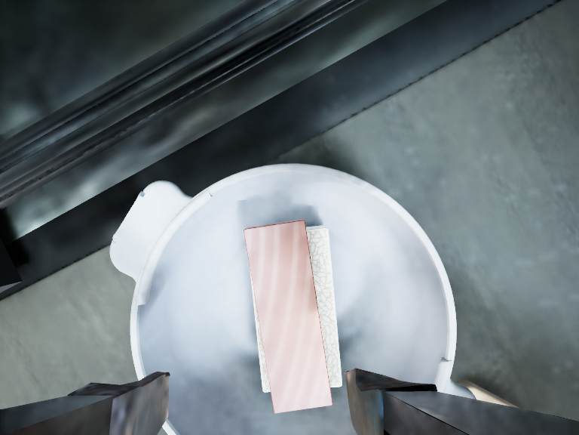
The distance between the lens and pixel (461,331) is 17 centimetres.
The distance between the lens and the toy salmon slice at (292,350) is 13 centimetres.
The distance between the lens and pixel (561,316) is 17 centimetres.
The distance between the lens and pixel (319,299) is 14 centimetres.
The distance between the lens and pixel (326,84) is 17 centimetres.
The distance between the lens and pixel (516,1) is 17 centimetres.
